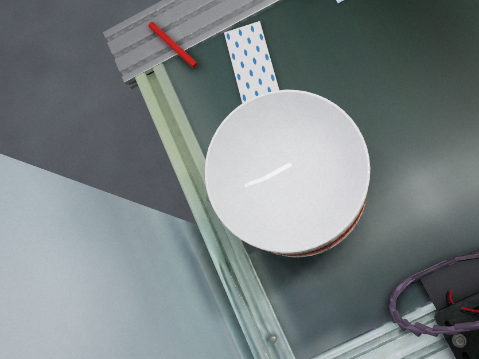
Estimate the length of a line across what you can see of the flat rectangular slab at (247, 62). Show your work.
Physical size: about 5.2 cm
Edge pixels: (232, 67), (270, 56)
Size in pixels = sqrt((270 - 232)^2 + (67 - 56)^2) = 40 px
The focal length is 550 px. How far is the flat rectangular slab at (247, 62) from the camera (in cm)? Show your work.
Depth = focal length * physical size / size in pixels = 550 * 5.2 / 40 = 71.5 cm
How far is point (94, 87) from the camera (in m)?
1.66
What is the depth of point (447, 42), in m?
0.70
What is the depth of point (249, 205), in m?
0.57
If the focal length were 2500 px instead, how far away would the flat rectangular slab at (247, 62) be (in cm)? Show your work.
Depth = focal length * physical size / size in pixels = 2500 * 5.2 / 40 = 325.0 cm
